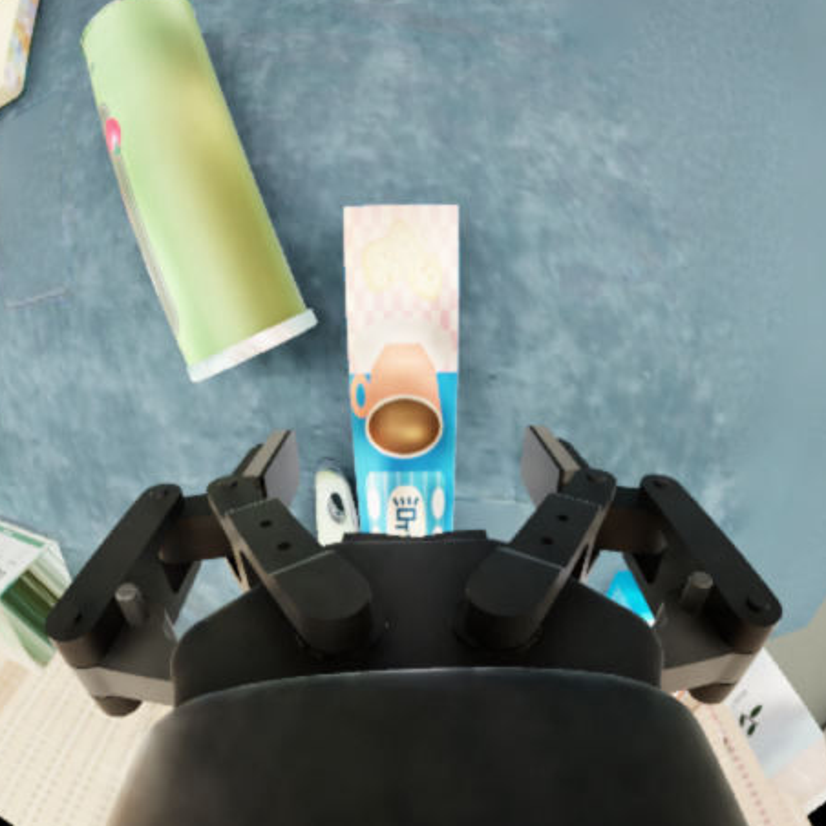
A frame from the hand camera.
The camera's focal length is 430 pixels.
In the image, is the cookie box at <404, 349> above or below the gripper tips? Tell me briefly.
The cookie box at <404, 349> appears above the gripper tips in the image.
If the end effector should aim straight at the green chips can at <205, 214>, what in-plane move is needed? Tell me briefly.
Adjust 0.088 metres to the left and 0.090 metres up.
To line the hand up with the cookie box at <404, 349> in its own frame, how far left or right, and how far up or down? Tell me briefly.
It's 0.002 metres to the left and 0.024 metres up.
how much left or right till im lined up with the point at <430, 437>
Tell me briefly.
Roughly 0.011 metres to the right for the point at <430, 437>.
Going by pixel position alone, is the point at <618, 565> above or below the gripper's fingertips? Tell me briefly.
In the picture, the point at <618, 565> is below the gripper's fingertips.
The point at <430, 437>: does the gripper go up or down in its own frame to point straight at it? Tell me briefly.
Move the gripper down.
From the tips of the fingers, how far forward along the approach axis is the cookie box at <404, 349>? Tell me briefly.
It's 0.056 metres.
